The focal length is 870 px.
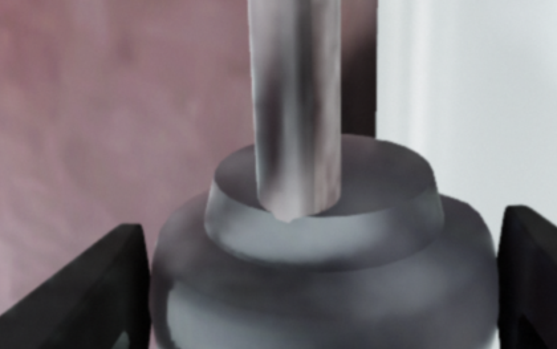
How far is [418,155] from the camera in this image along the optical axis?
0.12 metres

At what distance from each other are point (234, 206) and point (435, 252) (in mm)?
26

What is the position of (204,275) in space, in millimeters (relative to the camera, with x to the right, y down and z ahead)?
(-9, 12, 107)

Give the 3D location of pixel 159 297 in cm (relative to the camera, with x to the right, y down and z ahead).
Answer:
(-1.5, 1.6, 11.2)

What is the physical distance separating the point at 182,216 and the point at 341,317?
0.108 ft

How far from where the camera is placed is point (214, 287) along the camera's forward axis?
0.10 metres

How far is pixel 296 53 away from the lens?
0.10 metres

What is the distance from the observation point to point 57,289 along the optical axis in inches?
3.60

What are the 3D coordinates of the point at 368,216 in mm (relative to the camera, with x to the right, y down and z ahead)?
(11, 5, 104)

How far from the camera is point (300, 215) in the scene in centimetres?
10.3

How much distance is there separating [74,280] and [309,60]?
3.5 cm

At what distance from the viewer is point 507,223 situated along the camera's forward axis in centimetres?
11.0

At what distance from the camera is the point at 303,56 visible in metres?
0.10

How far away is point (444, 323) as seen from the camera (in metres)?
0.10

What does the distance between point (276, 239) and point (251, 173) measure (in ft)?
0.04

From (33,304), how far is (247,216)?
0.03m

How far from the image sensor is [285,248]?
0.343 ft
